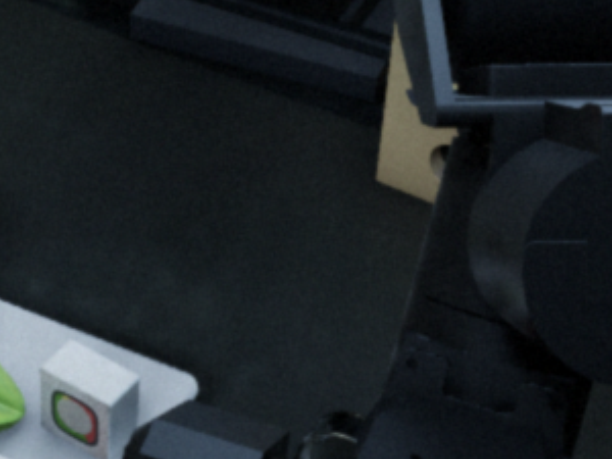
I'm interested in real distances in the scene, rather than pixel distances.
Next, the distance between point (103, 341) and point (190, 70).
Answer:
I'd say 21.6 centimeters.
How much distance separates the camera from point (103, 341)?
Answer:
Depth: 87.4 centimeters.
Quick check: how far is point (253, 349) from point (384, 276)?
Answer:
That's roughly 8.2 centimeters.
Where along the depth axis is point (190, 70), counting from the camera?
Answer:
104.0 centimeters from the camera.
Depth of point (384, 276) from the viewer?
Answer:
93.0 centimeters from the camera.
